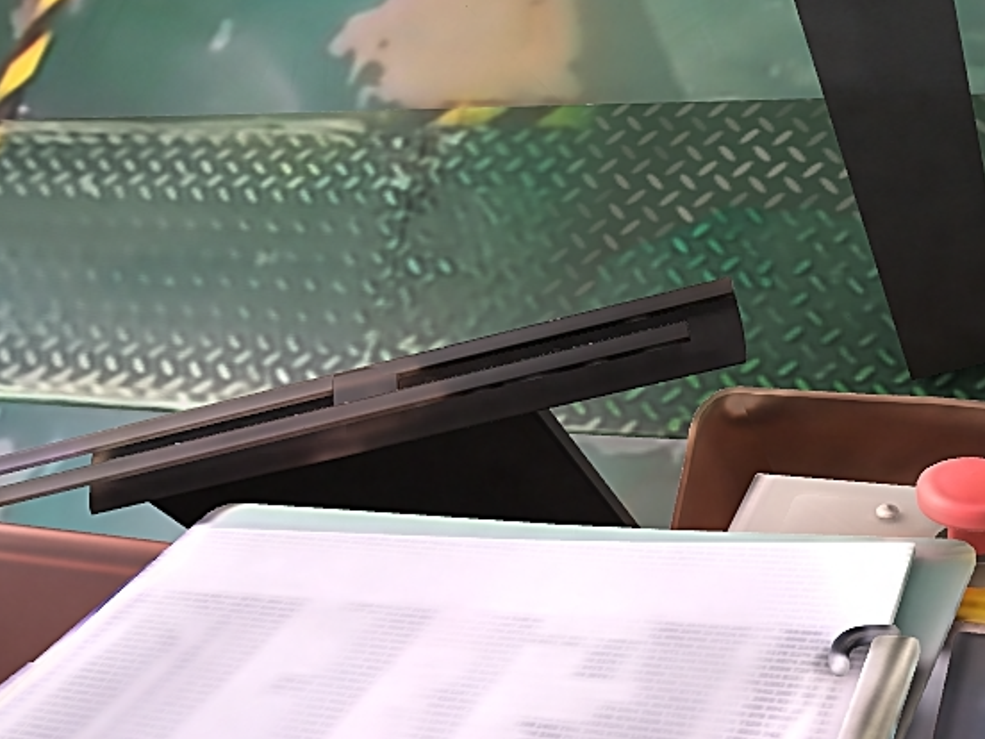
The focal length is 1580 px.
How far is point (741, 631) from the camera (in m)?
0.51
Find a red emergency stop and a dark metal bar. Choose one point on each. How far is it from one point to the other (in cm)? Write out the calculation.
Red emergency stop: at (960, 493), depth ≈ 53.7 cm
Dark metal bar: at (562, 359), depth ≈ 108.9 cm
Difference in the image plane ≈ 13.0 cm
Depth difference = 108.9 - 53.7 = 55.2 cm
Total distance = sqrt(difference in the image plane^2 + depth difference^2) = sqrt(13.0^2 + 55.2^2) = 56.7 cm
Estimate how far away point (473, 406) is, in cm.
112.3
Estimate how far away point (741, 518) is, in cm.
60.8
